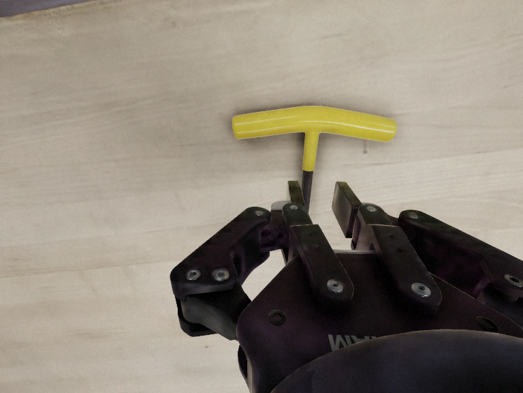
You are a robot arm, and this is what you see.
the yellow wrench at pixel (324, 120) camera distance	18.6 centimetres
closer to fingertips, pixel (58, 169) vs pixel (280, 76)	pixel (280, 76)
jaw alignment to the yellow wrench	0.9 centimetres right / 4.4 centimetres up
pixel (172, 200) side relative to gripper (left/right)	left
pixel (172, 200) along-axis offset from the fingertips	5.5 centimetres
Image vertical correction to aim the jaws at pixel (172, 200)	down
